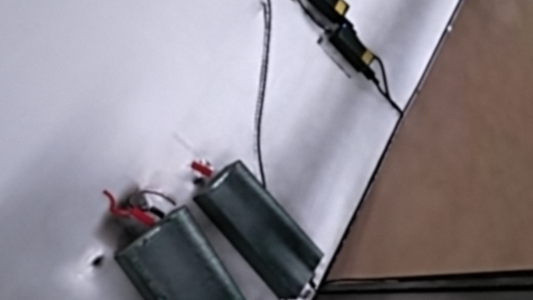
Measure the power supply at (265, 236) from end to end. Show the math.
Physical span ≈ 23.6 cm
Edges: (213, 177), (307, 283)
Span in the image = √((307 − 213)² + (283 − 177)²) = 142 px
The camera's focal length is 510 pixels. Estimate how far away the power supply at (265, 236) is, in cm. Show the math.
Distance = focal length × physical span ÷ span in the image = 510 × 23.6 ÷ 142 = 84.8 cm
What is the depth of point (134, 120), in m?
0.796
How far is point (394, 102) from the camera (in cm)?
111.9
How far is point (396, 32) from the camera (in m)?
1.172
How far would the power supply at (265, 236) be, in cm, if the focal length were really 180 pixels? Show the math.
Distance = focal length × physical span ÷ span in the image = 180 × 23.6 ÷ 142 = 29.9 cm
